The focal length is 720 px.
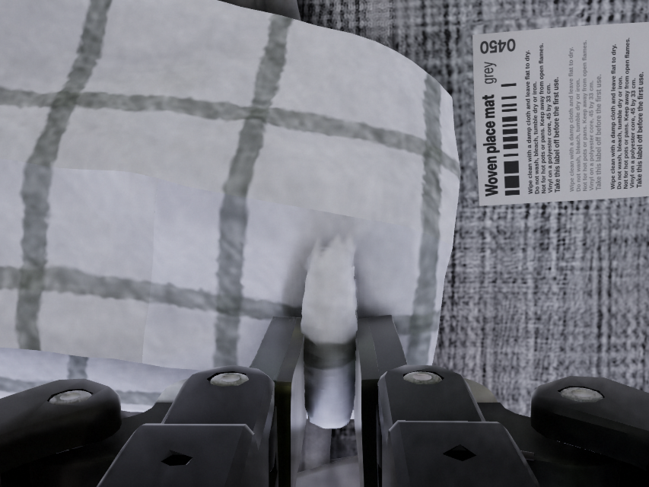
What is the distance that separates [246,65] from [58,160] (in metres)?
0.04

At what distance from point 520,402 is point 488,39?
0.329 feet

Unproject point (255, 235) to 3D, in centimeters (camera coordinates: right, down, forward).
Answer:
(-1.3, -0.1, 13.5)

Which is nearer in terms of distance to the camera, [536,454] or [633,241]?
[536,454]

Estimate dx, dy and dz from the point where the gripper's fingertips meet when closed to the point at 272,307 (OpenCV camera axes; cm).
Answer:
(-1.1, -1.1, 0.1)

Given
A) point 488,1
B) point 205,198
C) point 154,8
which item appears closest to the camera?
point 205,198

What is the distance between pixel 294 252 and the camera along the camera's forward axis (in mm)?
134

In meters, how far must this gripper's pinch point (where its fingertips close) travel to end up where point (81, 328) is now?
0.05

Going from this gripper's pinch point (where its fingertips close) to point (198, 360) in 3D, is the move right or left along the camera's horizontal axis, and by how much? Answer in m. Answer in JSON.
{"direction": "left", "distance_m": 0.027}

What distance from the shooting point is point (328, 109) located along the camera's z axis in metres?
0.15

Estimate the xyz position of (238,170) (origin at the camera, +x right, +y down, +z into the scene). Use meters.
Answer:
(-0.016, -0.014, 0.139)

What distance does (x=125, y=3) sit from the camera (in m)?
0.16

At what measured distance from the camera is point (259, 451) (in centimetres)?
7.7

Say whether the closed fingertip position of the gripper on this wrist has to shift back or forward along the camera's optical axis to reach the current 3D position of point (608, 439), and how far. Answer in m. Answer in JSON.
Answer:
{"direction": "back", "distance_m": 0.060}

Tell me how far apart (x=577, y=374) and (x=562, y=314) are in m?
0.02

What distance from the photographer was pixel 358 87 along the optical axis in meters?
0.15

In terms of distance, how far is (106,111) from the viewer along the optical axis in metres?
0.15

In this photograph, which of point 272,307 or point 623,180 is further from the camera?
point 623,180

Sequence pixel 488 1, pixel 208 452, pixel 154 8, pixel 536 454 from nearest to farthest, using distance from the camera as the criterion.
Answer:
pixel 208 452, pixel 536 454, pixel 154 8, pixel 488 1

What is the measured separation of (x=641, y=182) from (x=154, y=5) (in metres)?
0.13

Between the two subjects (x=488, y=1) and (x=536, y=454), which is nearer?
(x=536, y=454)

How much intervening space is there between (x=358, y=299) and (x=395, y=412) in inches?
2.04

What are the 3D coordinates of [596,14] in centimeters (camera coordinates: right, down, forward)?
(7.0, -5.9, 18.5)

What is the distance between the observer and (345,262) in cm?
12.8

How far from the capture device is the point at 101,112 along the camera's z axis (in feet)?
0.48

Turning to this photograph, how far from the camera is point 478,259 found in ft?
0.65
